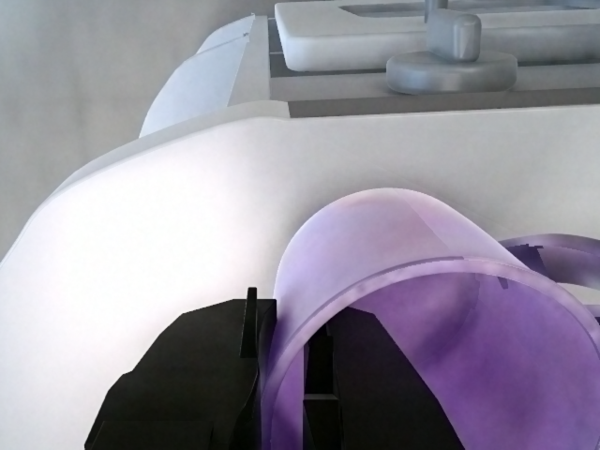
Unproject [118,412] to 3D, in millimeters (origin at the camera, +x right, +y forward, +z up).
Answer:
(-20, 75, -21)

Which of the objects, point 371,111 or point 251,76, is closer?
point 371,111

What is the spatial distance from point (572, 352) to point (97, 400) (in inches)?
4.32

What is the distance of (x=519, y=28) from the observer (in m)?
0.23

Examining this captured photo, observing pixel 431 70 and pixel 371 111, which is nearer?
pixel 371 111

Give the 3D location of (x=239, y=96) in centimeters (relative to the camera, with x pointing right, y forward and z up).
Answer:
(-1.8, 19.4, 3.8)

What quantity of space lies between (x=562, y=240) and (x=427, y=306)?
36 millimetres

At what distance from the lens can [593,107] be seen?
0.14m

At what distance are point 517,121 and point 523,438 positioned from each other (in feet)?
0.21

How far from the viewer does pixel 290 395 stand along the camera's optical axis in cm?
11.8

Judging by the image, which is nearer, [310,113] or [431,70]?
[310,113]

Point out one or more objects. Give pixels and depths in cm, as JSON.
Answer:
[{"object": "oven knob", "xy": [414, 74], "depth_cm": 17.9}]

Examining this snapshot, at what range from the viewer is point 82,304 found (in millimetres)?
151

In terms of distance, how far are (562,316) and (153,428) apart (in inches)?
2.42

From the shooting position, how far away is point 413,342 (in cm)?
14.3

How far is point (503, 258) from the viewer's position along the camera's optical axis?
93 millimetres

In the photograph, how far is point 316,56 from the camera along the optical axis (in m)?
0.23

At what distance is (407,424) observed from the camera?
0.238 feet
